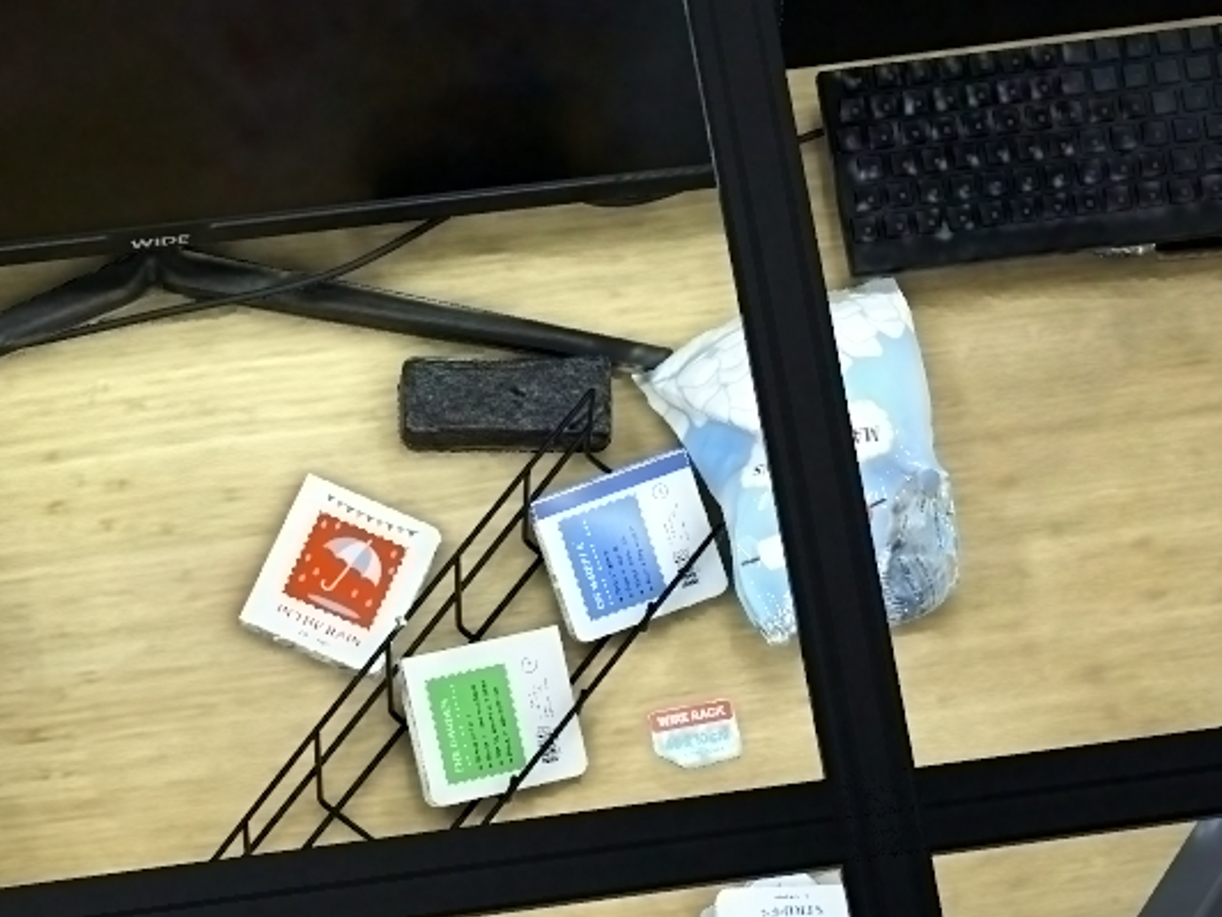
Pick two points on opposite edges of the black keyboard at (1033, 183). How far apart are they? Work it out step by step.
True size ~ 13.1 cm
Endpoints: (1017, 48), (1042, 257)
Apparent size = sqrt((1042 - 1017)**2 + (257 - 48)**2) = 210 px
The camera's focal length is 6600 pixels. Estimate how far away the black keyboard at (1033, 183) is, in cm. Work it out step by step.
Depth = focal length * true size / apparent size = 6600 * 13.1 / 210 = 411.7 cm
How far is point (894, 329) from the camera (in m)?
3.912
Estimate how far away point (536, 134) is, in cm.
384.6
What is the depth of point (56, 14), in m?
3.684
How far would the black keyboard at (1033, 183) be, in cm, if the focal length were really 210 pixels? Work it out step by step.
Depth = focal length * true size / apparent size = 210 * 13.1 / 210 = 13.1 cm
